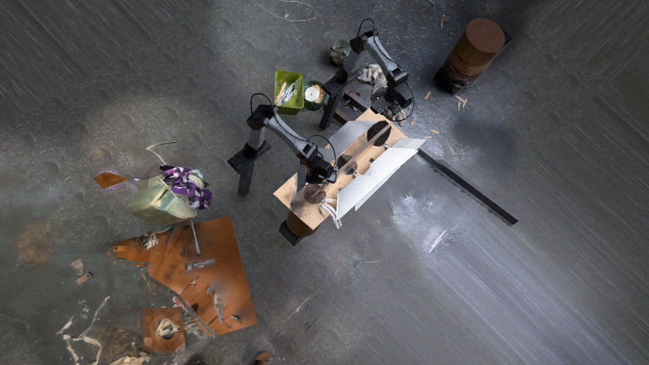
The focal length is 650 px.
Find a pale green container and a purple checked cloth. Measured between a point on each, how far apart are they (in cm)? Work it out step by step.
Pale green container: pixel (162, 203), depth ≈ 309.1 cm
Purple checked cloth: pixel (182, 177), depth ≈ 322.1 cm
Gap in the image plane ≈ 13.7 cm
Depth gap = 322.1 − 309.1 = 13.0 cm
Distance = √(gap in the image plane² + depth gap²) = √(13.7² + 13.0²) = 18.9 cm
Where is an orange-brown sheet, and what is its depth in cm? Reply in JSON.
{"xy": [209, 289], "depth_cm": 325.2}
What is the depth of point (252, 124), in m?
2.655
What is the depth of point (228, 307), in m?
3.236
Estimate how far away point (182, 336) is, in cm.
314.4
